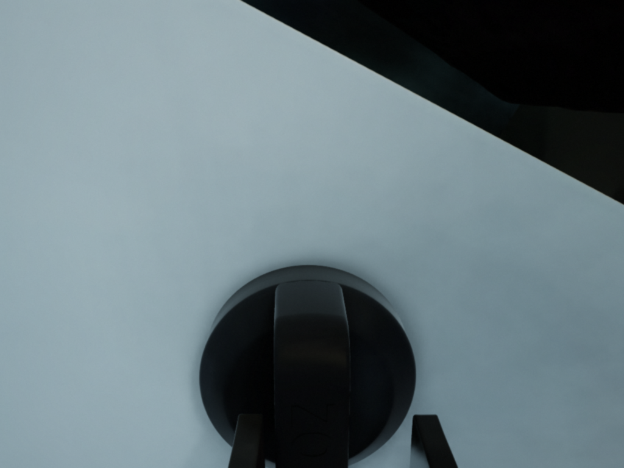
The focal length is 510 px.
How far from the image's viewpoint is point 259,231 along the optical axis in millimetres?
177

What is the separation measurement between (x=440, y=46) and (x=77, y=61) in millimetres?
249

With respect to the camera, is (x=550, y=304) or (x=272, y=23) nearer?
(x=272, y=23)

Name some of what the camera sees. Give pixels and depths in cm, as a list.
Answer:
- black lid (320, 352): 13.4 cm

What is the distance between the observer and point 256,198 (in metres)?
0.174

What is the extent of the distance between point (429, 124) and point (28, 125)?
0.428ft

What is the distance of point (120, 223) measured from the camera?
0.573ft

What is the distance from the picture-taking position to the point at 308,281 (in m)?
0.166

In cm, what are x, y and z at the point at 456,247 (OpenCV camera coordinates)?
(5.1, 0.5, 18.1)

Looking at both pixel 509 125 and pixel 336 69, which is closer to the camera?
pixel 336 69

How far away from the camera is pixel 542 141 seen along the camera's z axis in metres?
0.905

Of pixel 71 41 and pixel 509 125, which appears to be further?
pixel 509 125

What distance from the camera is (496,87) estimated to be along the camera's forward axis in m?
0.351

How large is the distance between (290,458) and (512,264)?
10.3 centimetres

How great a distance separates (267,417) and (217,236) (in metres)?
0.063

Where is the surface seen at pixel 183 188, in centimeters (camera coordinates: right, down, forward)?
(-4.3, -1.5, 17.2)

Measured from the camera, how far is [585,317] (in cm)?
19.0

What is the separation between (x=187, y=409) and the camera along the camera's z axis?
0.640 ft
